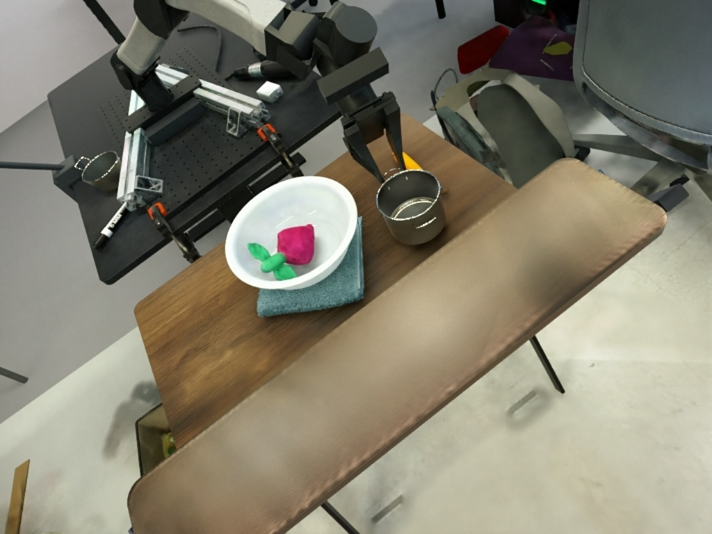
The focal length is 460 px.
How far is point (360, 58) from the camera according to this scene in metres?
0.58

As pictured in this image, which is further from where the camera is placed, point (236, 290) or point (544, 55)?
point (544, 55)

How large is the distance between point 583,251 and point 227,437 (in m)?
0.42

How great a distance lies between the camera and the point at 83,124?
127.1 centimetres

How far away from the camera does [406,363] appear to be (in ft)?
1.55

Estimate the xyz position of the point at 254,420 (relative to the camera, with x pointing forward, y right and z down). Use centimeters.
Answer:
(49.4, -10.8, 16.4)

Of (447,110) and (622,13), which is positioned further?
(447,110)

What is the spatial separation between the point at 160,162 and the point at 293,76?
1.145ft

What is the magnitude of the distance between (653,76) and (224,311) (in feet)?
3.06

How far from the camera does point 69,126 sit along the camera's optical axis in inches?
50.91

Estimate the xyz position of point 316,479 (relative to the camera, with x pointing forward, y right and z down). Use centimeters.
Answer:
(44.0, -3.7, 20.2)

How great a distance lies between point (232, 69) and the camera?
1.16 m

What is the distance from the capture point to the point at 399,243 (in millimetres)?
723

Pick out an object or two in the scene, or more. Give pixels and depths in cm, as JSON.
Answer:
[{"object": "board marker", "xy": [101, 238], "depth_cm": 92.1}, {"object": "steel pot", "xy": [407, 202], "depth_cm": 74.2}]

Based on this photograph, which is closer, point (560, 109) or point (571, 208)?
point (571, 208)

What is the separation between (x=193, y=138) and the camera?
101.3 cm

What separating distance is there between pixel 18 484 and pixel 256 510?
1634mm

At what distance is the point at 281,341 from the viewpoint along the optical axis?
27.39 inches
